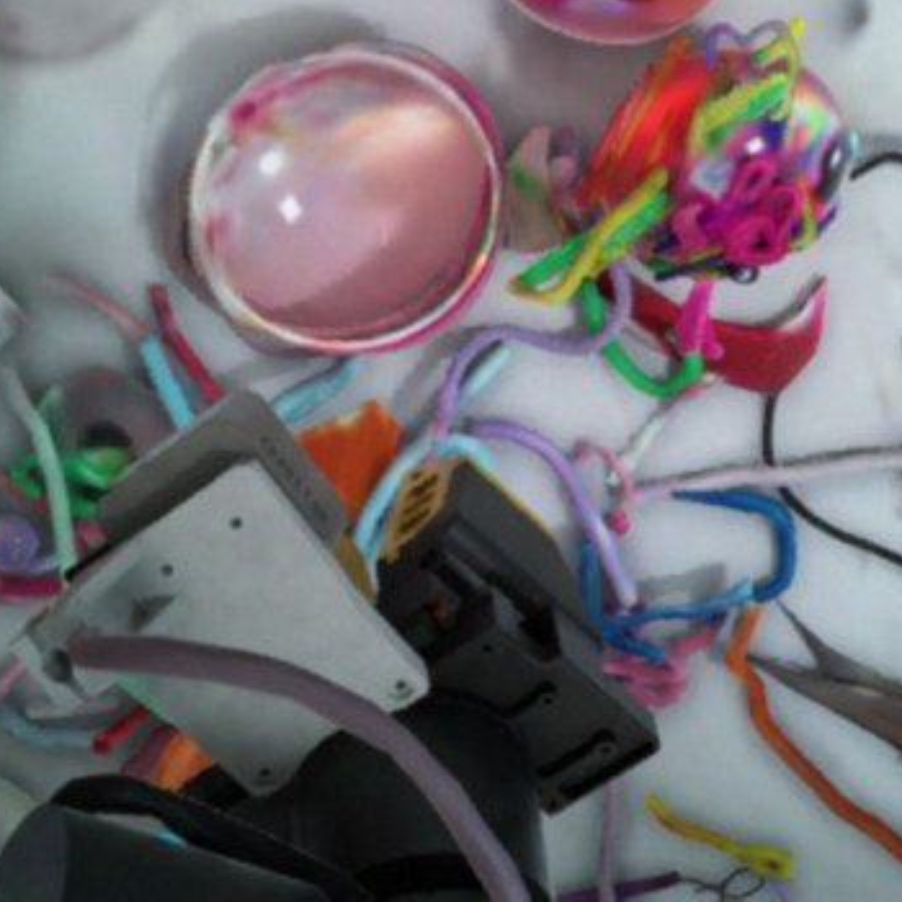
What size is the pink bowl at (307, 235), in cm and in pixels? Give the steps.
Real size ≈ 10.1 cm
Edges: (324, 52), (346, 352)
Size in the image = √((346 − 324)² + (352 − 52)²) = 301 px
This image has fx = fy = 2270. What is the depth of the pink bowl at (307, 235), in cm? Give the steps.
Depth = focal length × real size / size in the image = 2270 × 10.1 / 301 = 76.2 cm
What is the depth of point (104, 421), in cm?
80.6
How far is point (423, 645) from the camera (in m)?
0.513
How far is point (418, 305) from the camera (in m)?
0.763
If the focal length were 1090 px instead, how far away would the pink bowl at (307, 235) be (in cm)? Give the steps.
Depth = focal length × real size / size in the image = 1090 × 10.1 / 301 = 36.6 cm
